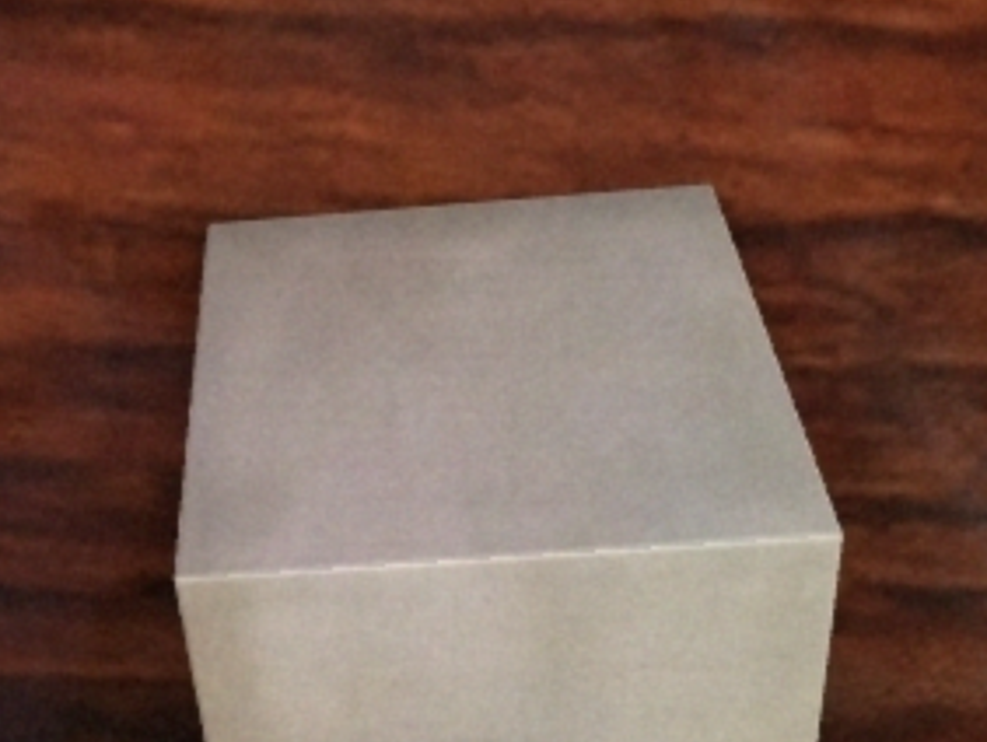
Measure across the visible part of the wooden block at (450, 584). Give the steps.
Real size: about 5.7 cm
Edge pixels: (178, 599), (839, 565)
Size in pixels = sqrt((839 - 178)^2 + (599 - 565)^2) = 662 px
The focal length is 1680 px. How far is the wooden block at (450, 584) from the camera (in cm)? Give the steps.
Distance from the camera = focal length * real size / size in pixels = 1680 * 5.7 / 662 = 14.5 cm
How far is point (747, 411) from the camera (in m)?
0.158
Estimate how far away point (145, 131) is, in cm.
18.7
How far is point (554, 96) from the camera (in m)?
0.184
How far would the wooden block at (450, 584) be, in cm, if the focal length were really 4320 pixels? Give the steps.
Distance from the camera = focal length * real size / size in pixels = 4320 * 5.7 / 662 = 37.2 cm
